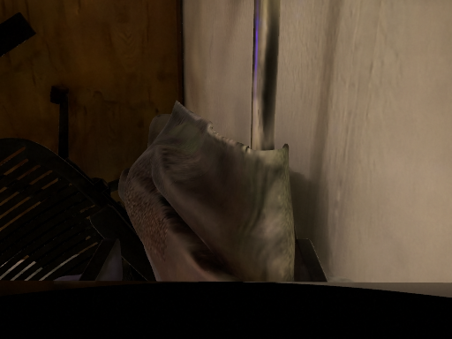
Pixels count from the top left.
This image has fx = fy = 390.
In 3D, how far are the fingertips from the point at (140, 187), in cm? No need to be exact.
About 31cm straight-line.
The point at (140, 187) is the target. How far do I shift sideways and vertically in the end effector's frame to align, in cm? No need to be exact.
Move 10cm left and 8cm down.
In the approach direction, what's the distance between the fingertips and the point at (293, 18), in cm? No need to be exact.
26cm.
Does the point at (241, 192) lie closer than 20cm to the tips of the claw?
Yes
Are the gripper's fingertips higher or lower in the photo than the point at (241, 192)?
In the photo, the gripper's fingertips appear lower than the point at (241, 192).
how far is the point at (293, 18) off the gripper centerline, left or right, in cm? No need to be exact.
From here, 8cm right.
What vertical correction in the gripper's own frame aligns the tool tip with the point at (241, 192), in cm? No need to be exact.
Shift 2cm down.
